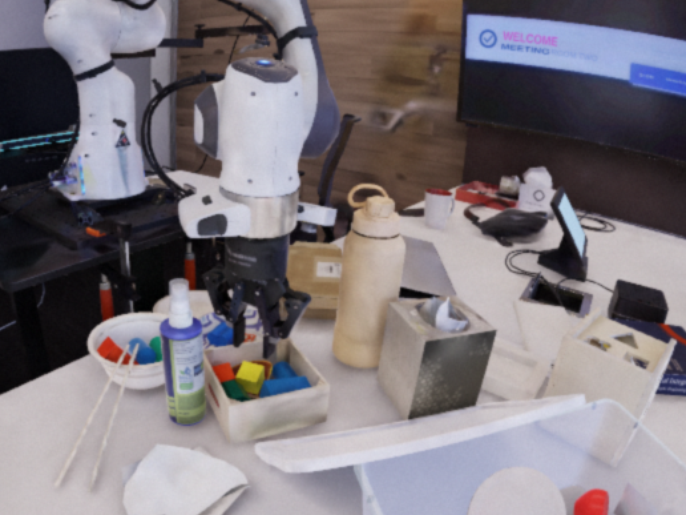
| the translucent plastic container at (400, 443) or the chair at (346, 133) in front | The translucent plastic container. |
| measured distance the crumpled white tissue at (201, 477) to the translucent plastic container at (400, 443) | 9 in. |
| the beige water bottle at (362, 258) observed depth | 26 in. |
